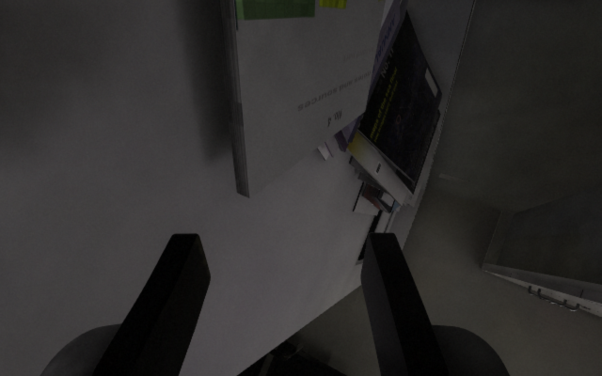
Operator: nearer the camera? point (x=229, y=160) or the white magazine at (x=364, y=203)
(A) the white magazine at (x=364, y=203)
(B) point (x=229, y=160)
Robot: B
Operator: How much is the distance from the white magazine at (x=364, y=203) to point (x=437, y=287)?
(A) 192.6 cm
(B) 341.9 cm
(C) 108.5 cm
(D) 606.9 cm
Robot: C
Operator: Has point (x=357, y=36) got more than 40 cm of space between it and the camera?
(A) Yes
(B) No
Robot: B
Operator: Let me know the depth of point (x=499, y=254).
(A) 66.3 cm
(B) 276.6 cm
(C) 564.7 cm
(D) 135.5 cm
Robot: D
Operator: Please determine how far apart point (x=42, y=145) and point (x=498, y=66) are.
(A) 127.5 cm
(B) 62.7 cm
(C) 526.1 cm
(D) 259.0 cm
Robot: B
